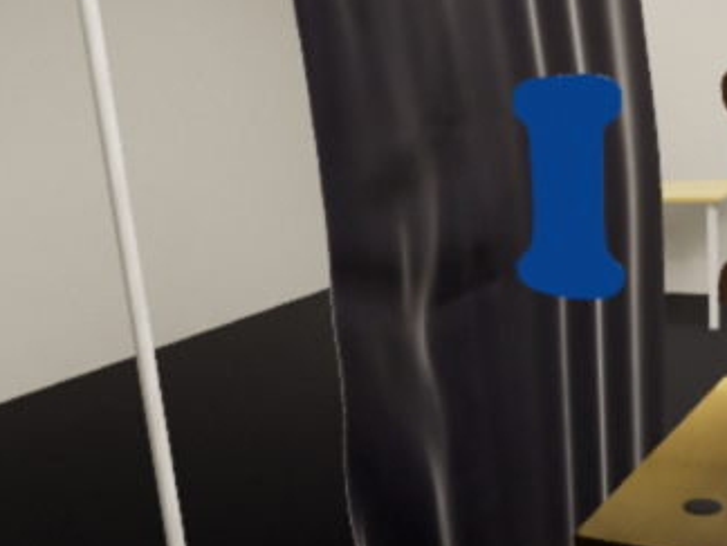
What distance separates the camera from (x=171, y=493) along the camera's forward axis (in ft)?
5.013

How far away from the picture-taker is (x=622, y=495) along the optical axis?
4.958ft

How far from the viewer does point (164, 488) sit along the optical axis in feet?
4.998

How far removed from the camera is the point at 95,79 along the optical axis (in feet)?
4.655

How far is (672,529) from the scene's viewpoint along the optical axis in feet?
4.510
